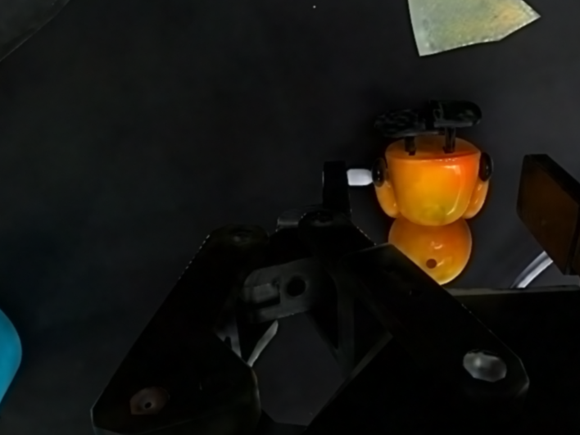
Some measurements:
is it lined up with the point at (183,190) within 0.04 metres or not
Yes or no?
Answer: No
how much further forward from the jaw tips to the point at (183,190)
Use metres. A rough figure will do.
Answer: 0.02 metres
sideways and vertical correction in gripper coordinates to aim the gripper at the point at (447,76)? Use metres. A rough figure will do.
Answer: 0.01 metres to the right, then 0.03 metres up
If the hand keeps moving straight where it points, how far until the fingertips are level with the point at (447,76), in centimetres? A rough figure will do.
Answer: 2 centimetres
